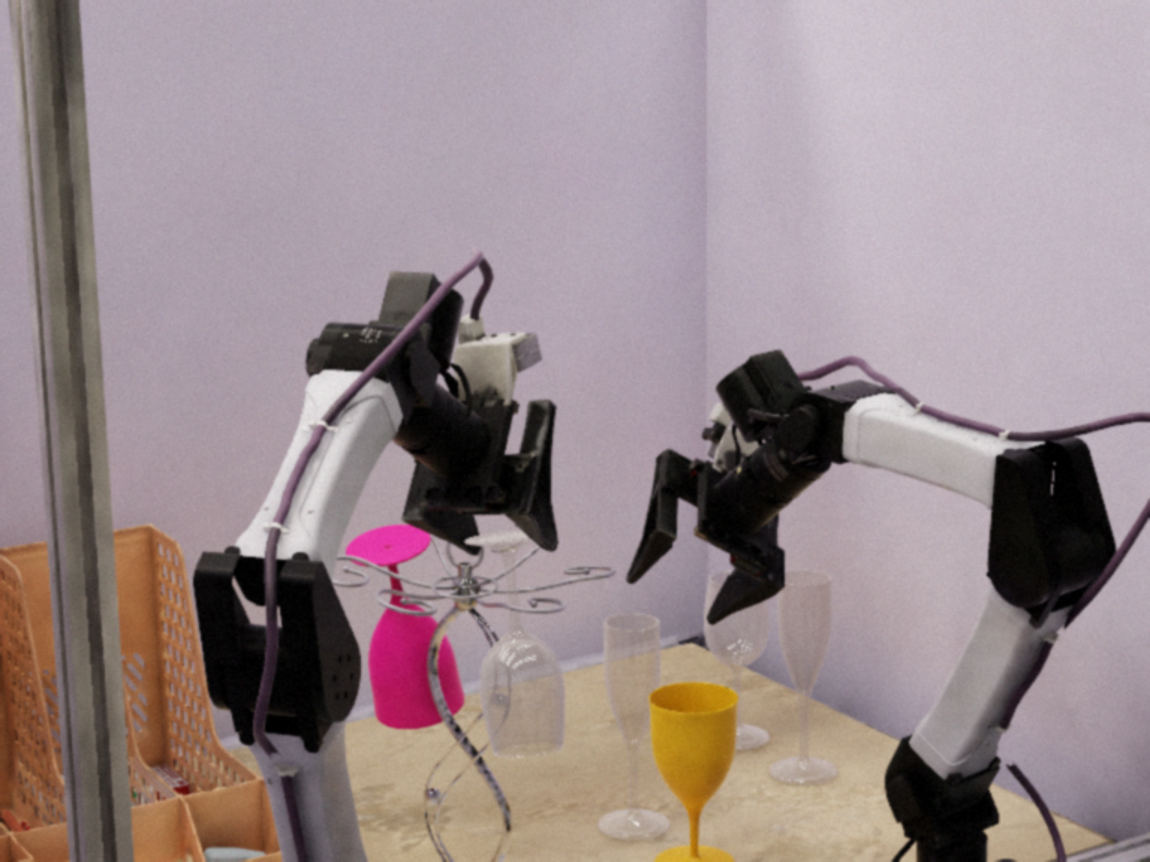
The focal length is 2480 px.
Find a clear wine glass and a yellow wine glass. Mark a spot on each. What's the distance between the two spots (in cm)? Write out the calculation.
Clear wine glass: at (535, 686), depth ≈ 201.5 cm
Yellow wine glass: at (692, 719), depth ≈ 226.5 cm
Difference across the image ≈ 15.0 cm
Depth difference = 226.5 − 201.5 = 25.0 cm
Distance = √(difference across the image² + depth difference²) = √(15.0² + 25.0²) = 29.2 cm
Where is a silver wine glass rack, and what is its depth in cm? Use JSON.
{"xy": [460, 584], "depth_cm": 212.4}
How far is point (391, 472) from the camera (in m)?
2.73
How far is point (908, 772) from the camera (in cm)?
217.5
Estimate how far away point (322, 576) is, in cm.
169.7
